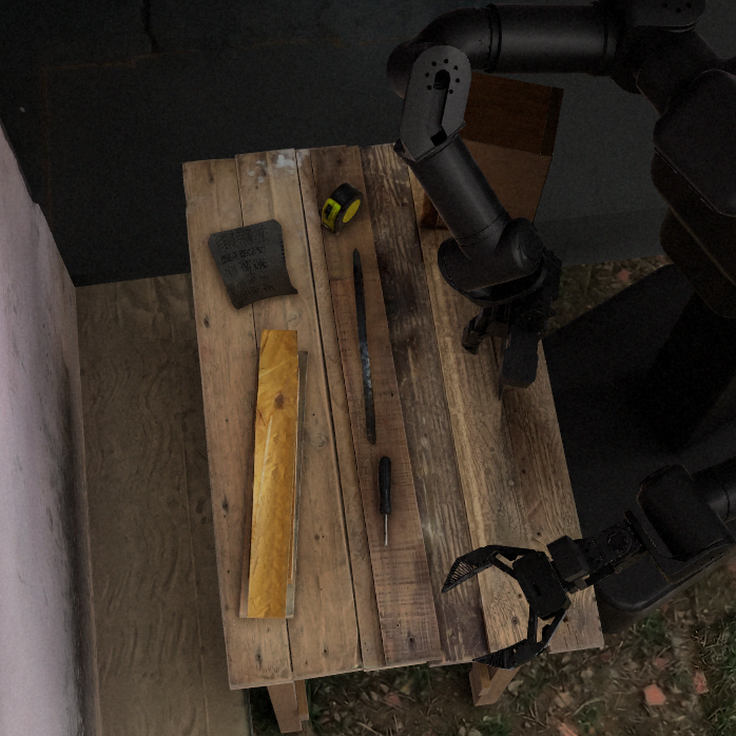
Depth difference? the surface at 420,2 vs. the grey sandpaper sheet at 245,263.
roughly 1.1 meters
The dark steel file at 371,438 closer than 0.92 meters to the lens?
no
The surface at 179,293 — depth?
roughly 2.9 meters
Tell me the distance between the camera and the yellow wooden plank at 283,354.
roughly 1.9 meters
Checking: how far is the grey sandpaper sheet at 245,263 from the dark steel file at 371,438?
roughly 0.4 meters
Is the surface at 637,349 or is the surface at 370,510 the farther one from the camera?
the surface at 637,349
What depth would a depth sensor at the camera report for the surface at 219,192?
roughly 2.1 meters
